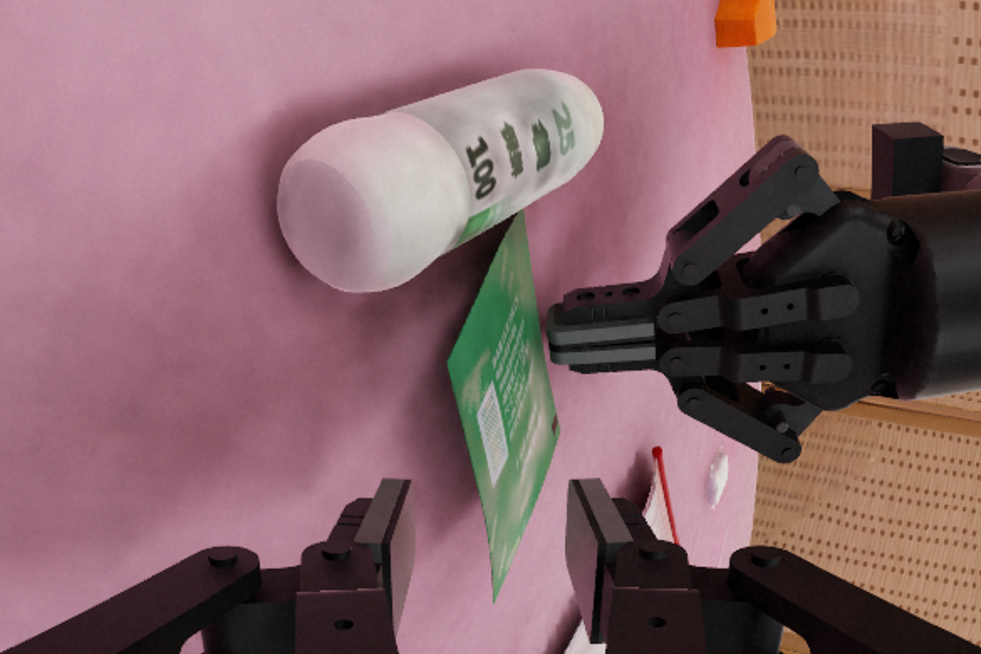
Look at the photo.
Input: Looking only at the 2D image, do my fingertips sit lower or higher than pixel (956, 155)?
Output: lower
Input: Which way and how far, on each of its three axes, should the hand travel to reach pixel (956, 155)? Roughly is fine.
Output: right 8 inches, up 4 inches and forward 4 inches
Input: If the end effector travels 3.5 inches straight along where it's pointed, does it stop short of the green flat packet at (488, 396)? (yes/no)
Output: no
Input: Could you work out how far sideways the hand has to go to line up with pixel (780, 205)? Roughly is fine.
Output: right 4 inches
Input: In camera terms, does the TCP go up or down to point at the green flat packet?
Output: up
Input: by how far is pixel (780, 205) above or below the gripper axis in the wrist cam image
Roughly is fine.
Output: up 3 inches
